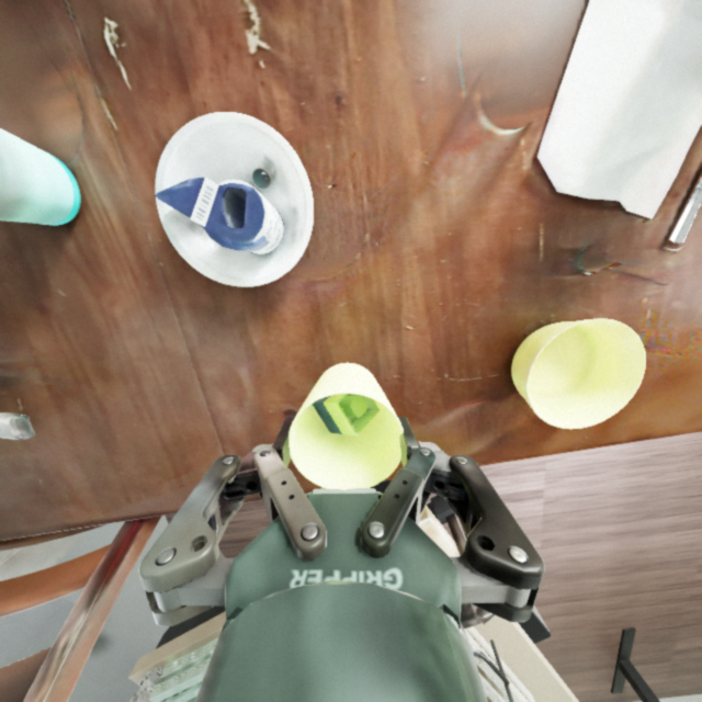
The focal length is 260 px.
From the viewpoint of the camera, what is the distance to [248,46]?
224 millimetres

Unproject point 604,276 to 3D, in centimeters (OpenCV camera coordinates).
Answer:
(28.0, -8.2, 28.3)

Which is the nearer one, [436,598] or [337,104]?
[436,598]

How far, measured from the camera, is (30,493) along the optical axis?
34.1 cm

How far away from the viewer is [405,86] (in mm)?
233

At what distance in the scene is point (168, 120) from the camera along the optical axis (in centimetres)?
23.6

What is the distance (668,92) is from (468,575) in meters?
0.423

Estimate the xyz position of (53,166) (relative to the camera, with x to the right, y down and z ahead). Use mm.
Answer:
(-262, -163, 226)

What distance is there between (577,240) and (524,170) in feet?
0.307

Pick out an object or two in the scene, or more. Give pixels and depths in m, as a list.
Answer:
- blue white container (241, 204): 0.234 m
- chair (69, 652): 0.255 m
- metal kitchenware (11, 428): 0.203 m
- silver utensil (692, 206): 0.262 m
- yellow cup (335, 472): 0.191 m

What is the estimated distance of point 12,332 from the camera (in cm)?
28.5

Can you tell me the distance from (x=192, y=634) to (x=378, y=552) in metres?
0.593

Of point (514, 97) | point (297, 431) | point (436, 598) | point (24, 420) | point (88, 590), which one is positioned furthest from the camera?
point (88, 590)

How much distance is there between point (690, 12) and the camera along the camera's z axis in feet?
0.711

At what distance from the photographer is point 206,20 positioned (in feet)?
0.716

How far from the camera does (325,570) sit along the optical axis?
0.290 ft

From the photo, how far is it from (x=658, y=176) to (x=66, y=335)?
25.19 inches
